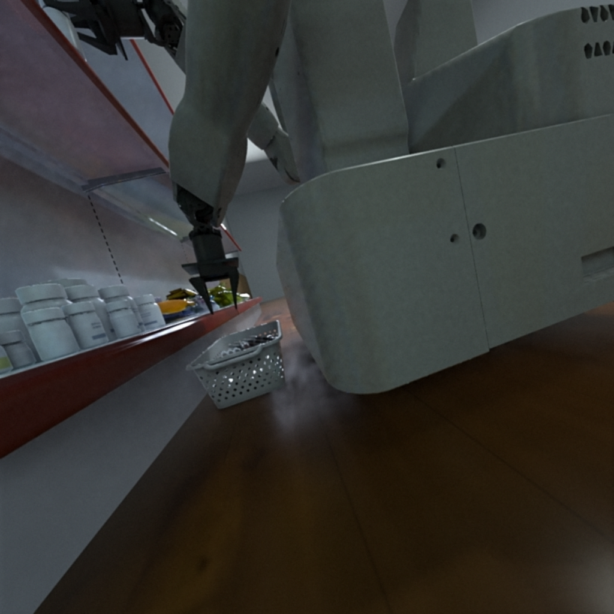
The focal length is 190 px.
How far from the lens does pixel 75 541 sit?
0.175 m

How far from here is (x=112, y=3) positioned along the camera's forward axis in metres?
0.411

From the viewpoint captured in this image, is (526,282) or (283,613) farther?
(526,282)

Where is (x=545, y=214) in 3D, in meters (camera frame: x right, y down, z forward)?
(0.227, -0.088, 0.185)

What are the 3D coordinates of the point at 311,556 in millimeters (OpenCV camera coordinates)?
(3, 169, 132)

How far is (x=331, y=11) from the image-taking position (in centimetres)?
28.6

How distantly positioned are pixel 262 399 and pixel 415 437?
0.813 feet

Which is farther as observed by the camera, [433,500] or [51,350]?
[51,350]

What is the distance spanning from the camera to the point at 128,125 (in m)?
0.515

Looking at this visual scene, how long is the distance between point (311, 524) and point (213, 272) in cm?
37.6

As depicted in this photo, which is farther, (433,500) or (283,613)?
(433,500)

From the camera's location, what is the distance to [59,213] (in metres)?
0.564

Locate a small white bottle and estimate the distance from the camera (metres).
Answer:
(51,334), 0.224 metres

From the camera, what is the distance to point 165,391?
0.326m

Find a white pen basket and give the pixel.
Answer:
(209,367)

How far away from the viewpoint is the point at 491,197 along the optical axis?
0.174m

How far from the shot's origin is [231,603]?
12.1 cm

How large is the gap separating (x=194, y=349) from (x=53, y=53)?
62.3cm

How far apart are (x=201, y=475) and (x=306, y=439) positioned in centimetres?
12.6
